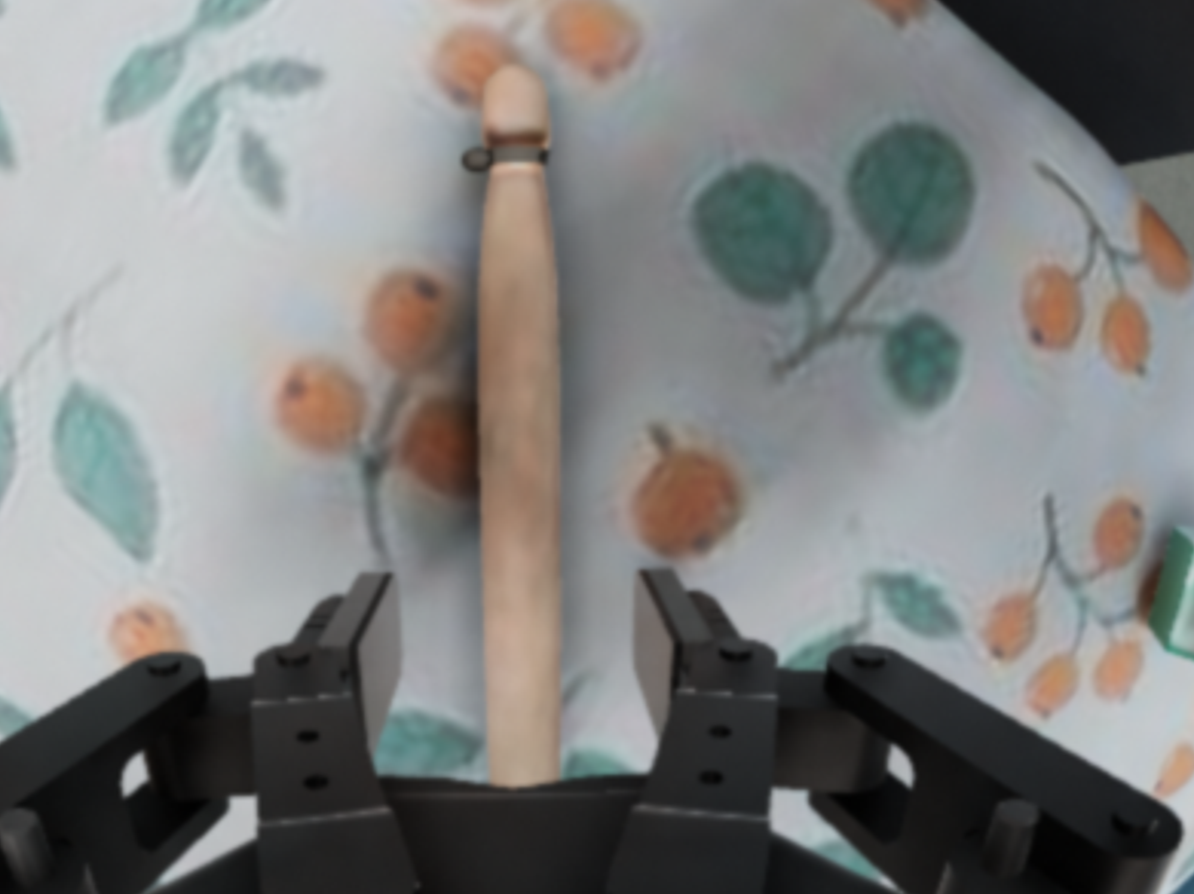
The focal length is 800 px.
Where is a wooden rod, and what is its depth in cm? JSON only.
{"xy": [509, 277], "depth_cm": 15.4}
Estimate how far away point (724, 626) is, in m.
0.128
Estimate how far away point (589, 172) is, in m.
0.168
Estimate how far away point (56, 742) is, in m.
0.077
